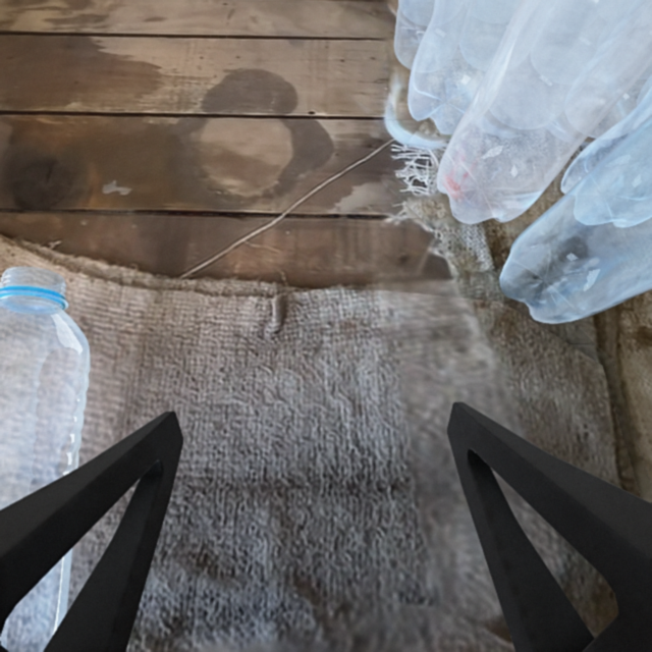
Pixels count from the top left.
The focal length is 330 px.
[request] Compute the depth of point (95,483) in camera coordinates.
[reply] 7.0 cm.
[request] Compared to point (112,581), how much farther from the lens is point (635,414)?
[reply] 12.8 cm.
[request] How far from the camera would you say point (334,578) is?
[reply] 18.2 cm.
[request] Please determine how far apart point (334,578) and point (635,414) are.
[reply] 20.9 cm.
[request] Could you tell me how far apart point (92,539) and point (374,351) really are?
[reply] 19.7 cm.
